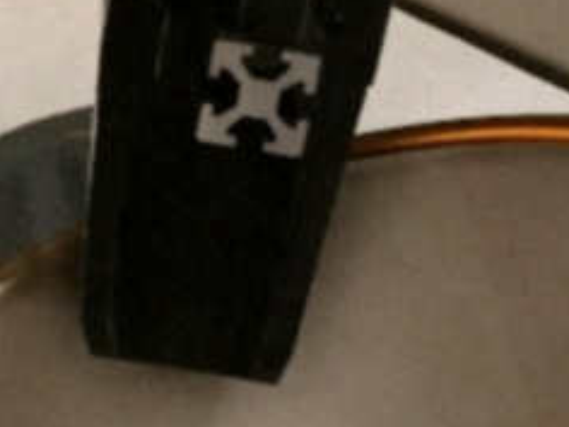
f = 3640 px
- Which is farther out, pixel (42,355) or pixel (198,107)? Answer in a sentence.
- Pixel (42,355) is further.
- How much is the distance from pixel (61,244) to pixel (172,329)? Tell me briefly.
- Around 16 mm.
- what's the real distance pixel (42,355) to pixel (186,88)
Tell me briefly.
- Roughly 44 mm in a straight line.
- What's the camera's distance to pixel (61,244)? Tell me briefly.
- Depth: 384 mm.
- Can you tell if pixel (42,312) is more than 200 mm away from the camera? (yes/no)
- Yes.
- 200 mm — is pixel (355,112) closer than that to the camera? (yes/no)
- No.
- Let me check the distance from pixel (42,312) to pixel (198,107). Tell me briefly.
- Best guess: 56 mm.
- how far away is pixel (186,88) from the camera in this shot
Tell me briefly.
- Looks like 354 mm.
